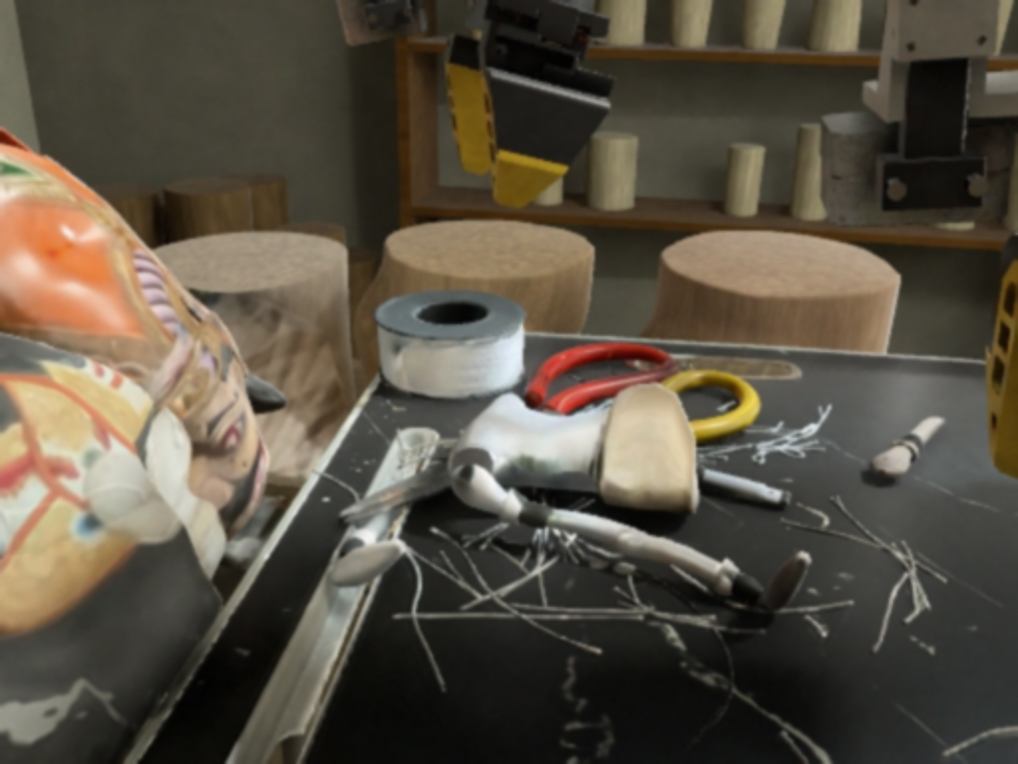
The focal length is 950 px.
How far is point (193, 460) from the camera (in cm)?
41.4
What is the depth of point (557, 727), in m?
0.300
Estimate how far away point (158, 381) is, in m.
0.390
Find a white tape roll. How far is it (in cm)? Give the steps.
Pixel: (486, 325)
Edge pixels: (380, 345), (522, 345)
Size in pixels = 522 − 380 = 142 px
True size ≈ 8.1 cm
Distance from the camera = focal length × true size / size in pixels = 950 × 8.1 / 142 = 54.2 cm
